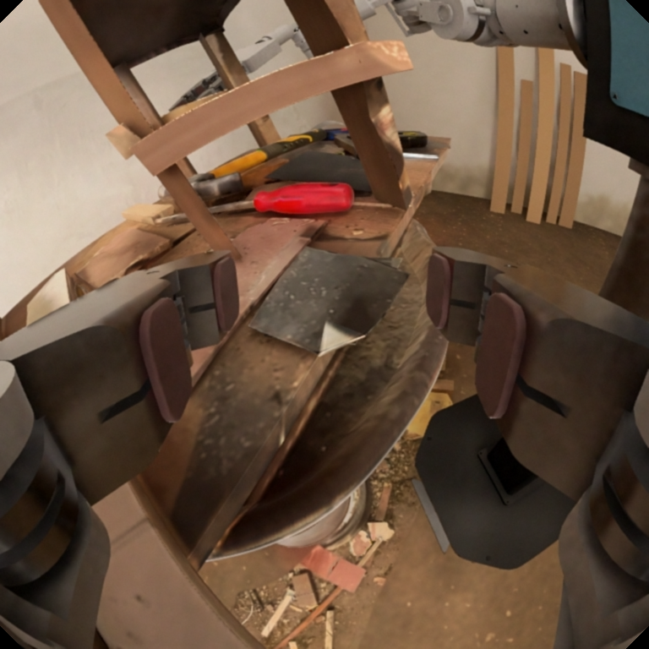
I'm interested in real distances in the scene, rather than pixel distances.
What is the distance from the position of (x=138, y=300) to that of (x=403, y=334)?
192 mm

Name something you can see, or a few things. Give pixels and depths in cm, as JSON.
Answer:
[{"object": "red screwdriver", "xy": [330, 192], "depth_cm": 25.5}, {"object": "wooden stool", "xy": [356, 72], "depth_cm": 15.1}, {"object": "pink square", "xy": [346, 580], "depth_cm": 69.4}]

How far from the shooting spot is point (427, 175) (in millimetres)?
335

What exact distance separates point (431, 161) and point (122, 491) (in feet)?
1.576

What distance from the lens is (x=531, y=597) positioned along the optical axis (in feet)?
1.715

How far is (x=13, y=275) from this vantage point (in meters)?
0.533

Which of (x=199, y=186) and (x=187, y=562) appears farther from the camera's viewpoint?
(x=199, y=186)

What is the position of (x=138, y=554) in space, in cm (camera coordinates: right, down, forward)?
(-7.3, 9.0, 7.9)

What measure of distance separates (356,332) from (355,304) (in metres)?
0.022

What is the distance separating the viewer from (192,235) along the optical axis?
0.977 feet

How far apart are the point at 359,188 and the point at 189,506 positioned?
301 millimetres

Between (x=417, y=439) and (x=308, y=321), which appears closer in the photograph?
(x=308, y=321)

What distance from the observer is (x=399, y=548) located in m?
0.763

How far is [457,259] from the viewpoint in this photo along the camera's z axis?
0.106 metres

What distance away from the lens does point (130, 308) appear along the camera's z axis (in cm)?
5.6

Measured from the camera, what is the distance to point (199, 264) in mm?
108

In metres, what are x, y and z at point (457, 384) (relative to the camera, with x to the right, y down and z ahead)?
(0.552, 0.247, 1.168)

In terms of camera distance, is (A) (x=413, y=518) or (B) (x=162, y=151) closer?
(B) (x=162, y=151)
